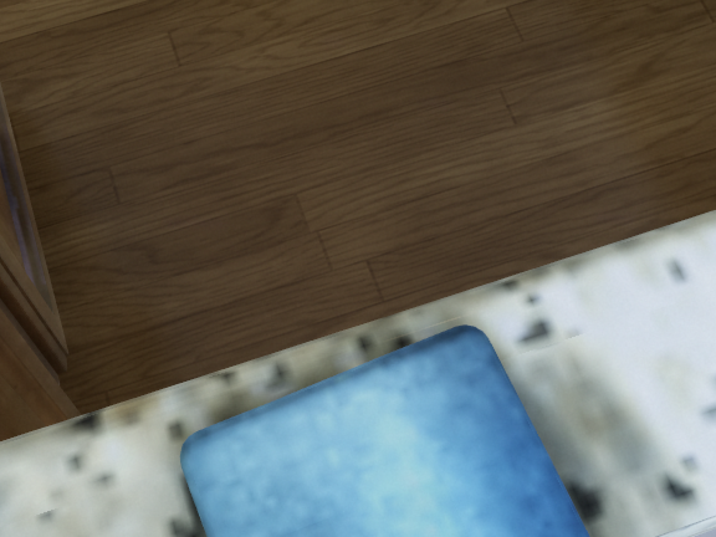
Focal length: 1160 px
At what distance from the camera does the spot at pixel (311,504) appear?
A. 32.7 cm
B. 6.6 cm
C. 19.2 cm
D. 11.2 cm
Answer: A
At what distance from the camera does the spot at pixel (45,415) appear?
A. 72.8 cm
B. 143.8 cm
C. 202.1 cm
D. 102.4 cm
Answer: D
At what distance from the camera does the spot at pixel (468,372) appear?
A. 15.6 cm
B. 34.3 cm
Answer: B
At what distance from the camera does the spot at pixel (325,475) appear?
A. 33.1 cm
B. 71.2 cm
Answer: A
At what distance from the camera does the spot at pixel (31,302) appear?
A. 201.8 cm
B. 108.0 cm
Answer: B
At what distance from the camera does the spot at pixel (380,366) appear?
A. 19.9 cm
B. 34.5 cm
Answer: B
